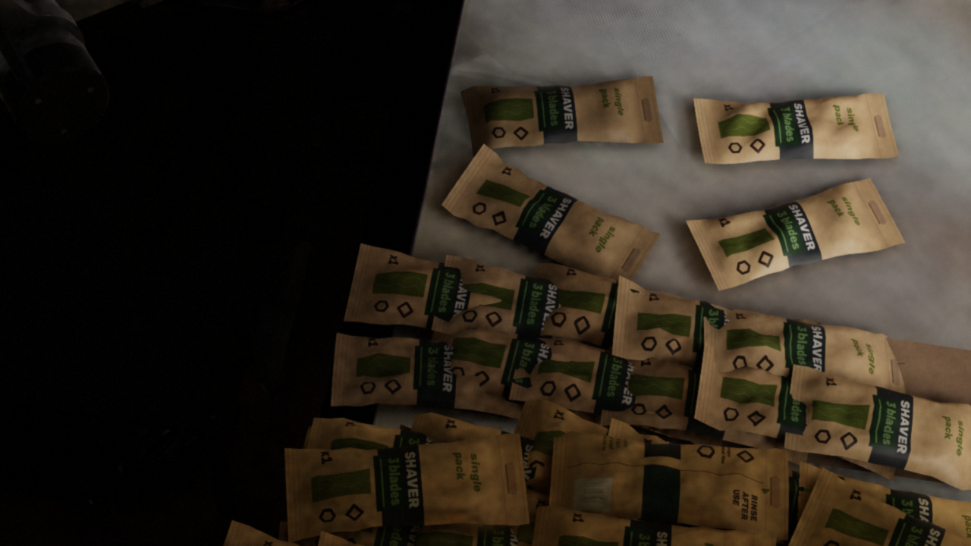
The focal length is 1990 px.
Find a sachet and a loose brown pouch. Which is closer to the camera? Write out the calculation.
Sachet: at (312, 477), depth ≈ 127.3 cm
Loose brown pouch: at (607, 104), depth ≈ 155.6 cm
Depths: 127.3 < 155.6
Answer: sachet
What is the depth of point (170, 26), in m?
2.062
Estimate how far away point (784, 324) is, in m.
1.431
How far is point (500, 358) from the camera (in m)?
1.412
